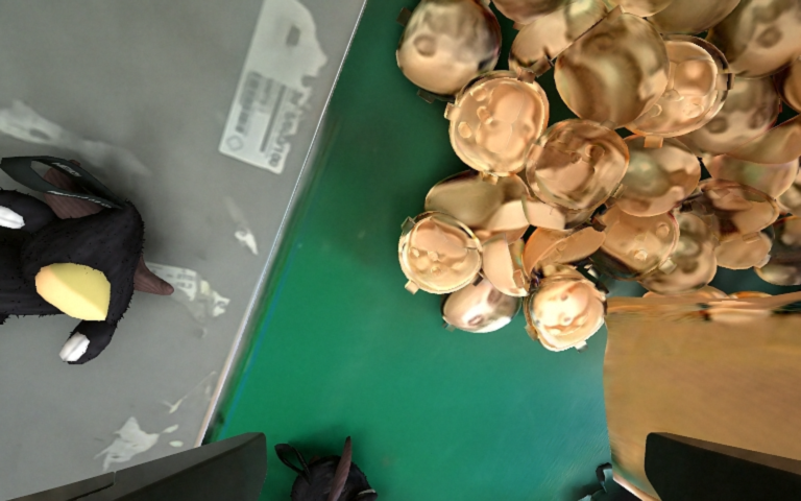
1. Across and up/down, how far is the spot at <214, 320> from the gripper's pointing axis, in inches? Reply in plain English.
The sideways and vertical offset from the gripper's axis to the spot at <214, 320> is 4.7in left and 0.6in down.
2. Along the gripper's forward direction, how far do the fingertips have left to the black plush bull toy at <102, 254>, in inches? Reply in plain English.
Moving straight along its axis, the tool tip reaches the level of the black plush bull toy at <102, 254> after 3.7in.
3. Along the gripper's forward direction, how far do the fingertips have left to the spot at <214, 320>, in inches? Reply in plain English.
Moving straight along its axis, the tool tip reaches the level of the spot at <214, 320> after 5.9in.
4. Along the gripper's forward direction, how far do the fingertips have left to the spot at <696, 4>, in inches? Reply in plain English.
Moving straight along its axis, the tool tip reaches the level of the spot at <696, 4> after 5.2in.
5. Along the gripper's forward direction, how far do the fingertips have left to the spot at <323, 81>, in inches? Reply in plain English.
Moving straight along its axis, the tool tip reaches the level of the spot at <323, 81> after 4.9in.
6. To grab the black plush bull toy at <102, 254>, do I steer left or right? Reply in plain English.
In the photo, the black plush bull toy at <102, 254> is found to the left of the gripper.
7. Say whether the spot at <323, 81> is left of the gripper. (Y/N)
Y.
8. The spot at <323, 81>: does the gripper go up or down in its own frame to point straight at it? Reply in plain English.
To aim directly at the spot at <323, 81>, the end effector must shift, in its own frame, up.
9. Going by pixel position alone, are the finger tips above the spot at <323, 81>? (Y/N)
N.
